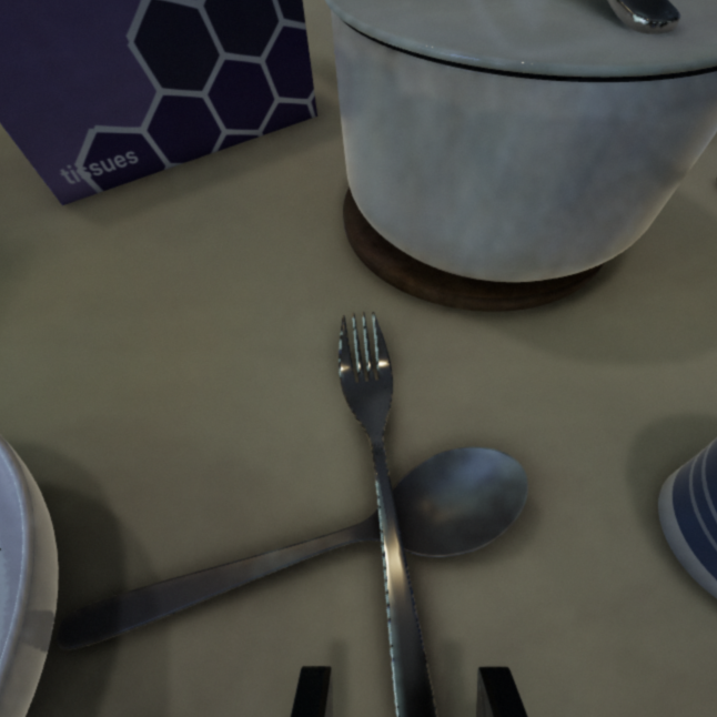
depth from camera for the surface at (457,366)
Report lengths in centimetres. 21
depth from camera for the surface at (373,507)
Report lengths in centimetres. 17
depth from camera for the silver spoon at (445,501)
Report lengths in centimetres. 17
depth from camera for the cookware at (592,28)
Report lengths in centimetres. 15
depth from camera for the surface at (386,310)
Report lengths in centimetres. 24
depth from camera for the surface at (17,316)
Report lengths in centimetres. 25
